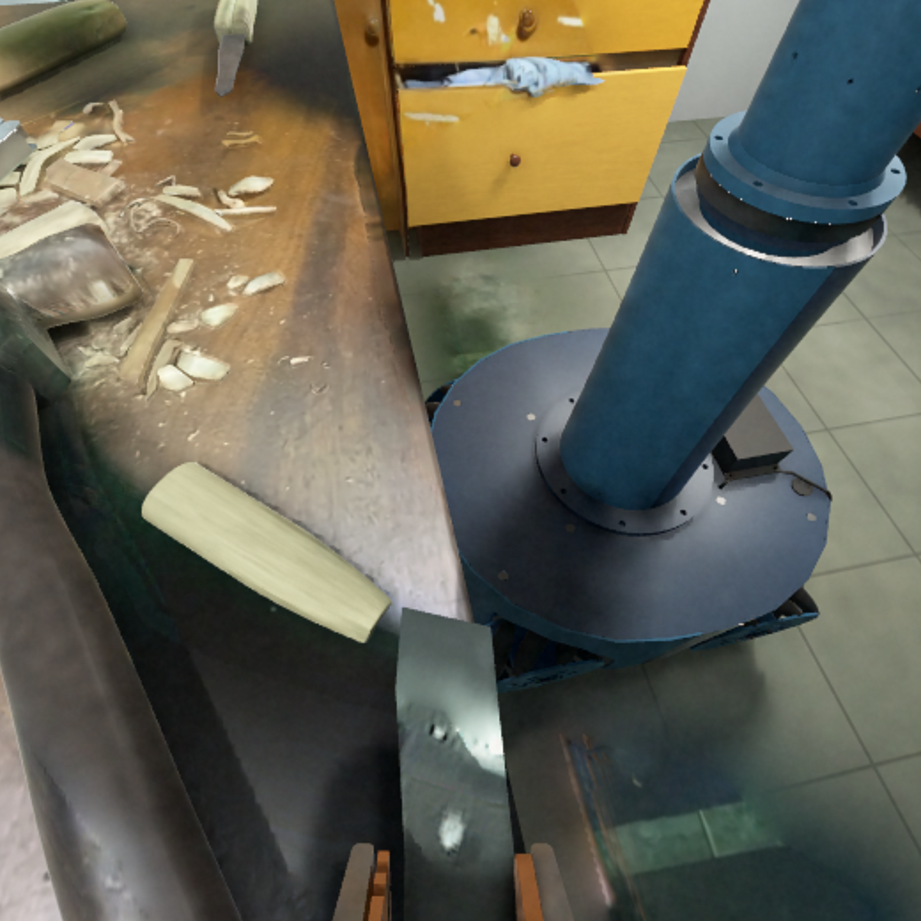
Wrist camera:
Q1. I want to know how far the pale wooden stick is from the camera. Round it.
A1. 0.16 m.

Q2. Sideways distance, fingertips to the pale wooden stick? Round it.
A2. Left by 0.07 m.

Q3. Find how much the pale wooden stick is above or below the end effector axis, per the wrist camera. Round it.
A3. Up by 0.04 m.

